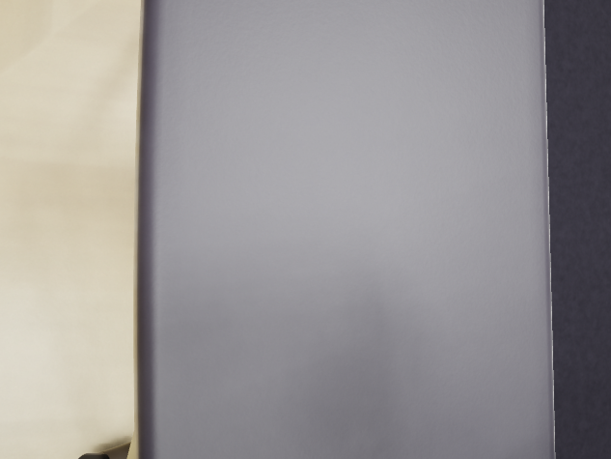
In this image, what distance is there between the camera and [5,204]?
703 mm

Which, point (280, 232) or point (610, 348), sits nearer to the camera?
point (280, 232)

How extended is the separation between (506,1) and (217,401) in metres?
0.084

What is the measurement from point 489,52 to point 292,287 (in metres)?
0.054

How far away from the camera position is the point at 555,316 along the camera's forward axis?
1.133 feet

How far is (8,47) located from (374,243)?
72.8 cm

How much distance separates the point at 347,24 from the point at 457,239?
0.040 meters

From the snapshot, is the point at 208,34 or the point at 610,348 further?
the point at 610,348

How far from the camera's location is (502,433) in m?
0.107

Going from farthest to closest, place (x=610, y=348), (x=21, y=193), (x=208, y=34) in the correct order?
1. (x=21, y=193)
2. (x=610, y=348)
3. (x=208, y=34)

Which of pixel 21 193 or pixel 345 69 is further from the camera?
pixel 21 193

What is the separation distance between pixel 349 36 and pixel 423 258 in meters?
0.038

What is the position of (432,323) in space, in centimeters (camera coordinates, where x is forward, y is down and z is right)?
(10.4, 1.6, 2.1)

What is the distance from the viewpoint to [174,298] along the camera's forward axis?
0.090 metres

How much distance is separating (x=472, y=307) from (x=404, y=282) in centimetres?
1.4

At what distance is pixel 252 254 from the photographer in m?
0.094

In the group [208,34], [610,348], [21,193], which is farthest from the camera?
[21,193]

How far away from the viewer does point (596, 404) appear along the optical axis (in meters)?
0.354

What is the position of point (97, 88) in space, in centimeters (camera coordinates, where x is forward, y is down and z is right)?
(74.1, -16.2, -24.0)

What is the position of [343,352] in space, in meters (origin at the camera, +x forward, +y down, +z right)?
(0.098, 0.019, 0.006)

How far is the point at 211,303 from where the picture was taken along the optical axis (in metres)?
0.092

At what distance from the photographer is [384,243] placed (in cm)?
10.2

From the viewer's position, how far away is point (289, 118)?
9.7 cm
